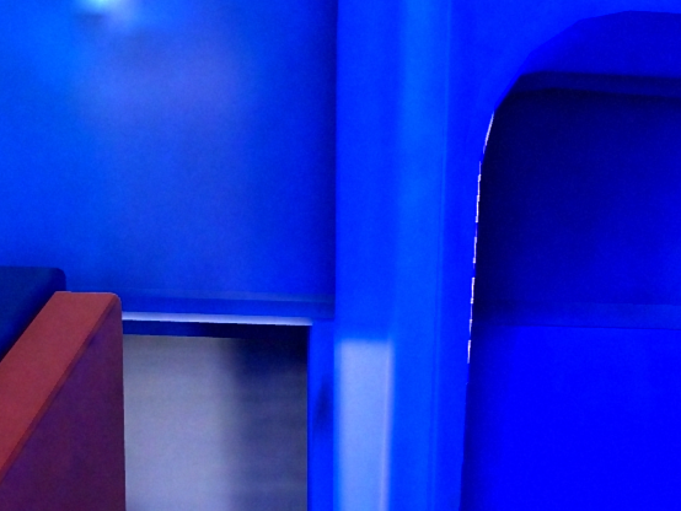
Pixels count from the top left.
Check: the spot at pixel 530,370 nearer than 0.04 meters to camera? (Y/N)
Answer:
N.
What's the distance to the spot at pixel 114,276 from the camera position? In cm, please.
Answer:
That's 9.1 centimeters.
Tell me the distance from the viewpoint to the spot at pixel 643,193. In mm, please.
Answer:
The depth is 90 millimeters.
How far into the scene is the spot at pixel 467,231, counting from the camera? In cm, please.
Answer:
The spot at pixel 467,231 sits about 7.0 centimeters away.
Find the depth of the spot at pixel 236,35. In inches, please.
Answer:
That's 3.6 inches.
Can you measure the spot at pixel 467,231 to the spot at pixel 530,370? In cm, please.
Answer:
2.4 centimeters or so.
